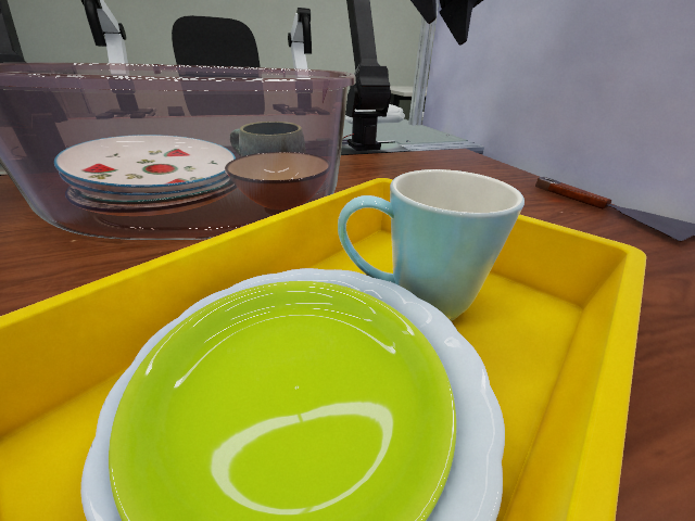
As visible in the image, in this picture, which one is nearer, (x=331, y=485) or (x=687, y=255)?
(x=331, y=485)

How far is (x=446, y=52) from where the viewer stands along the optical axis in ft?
2.862

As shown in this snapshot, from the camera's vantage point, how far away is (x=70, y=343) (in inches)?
6.86

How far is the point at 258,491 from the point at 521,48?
852 millimetres

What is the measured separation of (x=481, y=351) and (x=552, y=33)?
26.78 inches

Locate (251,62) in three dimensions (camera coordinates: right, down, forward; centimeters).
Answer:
(-57.6, -118.8, 187.4)

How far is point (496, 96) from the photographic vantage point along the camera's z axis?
0.734 m

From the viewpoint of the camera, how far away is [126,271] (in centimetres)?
19.1

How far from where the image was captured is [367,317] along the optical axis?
205 millimetres

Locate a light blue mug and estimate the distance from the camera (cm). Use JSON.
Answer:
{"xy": [450, 217], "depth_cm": 17.8}

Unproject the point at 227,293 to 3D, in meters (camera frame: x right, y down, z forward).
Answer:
(-0.079, 0.022, 0.207)

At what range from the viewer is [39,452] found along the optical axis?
159 mm

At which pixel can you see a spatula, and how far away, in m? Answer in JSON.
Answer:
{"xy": [680, 230], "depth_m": 0.394}

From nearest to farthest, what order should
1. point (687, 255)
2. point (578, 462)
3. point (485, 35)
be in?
point (578, 462) < point (687, 255) < point (485, 35)

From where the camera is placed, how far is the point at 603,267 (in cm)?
24.4

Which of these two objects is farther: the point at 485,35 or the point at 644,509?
the point at 485,35

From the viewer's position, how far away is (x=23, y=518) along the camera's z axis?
136 mm

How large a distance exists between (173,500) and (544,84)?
2.651 ft
